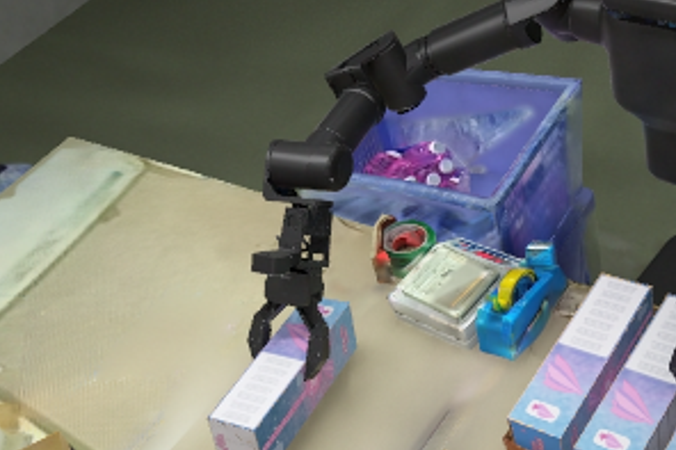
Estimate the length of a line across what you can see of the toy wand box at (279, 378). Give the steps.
Actual span ≈ 13.1 cm
Edge pixels: (253, 360), (317, 404)
Apparent span = sqrt((317 - 253)^2 + (404 - 360)^2) = 78 px
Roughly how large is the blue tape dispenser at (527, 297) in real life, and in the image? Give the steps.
Actual span ≈ 20.6 cm
Edge pixels: (482, 351), (556, 263)
Apparent span = sqrt((556 - 482)^2 + (351 - 263)^2) = 115 px
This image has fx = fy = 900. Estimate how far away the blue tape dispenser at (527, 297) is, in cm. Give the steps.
Depth = focal length * actual span / apparent span = 900 * 20.6 / 115 = 161.2 cm
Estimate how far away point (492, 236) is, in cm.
173.0
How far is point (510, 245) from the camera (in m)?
1.770
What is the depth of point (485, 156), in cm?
215.0
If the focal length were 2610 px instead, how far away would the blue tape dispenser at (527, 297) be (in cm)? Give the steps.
Depth = focal length * actual span / apparent span = 2610 * 20.6 / 115 = 467.5 cm
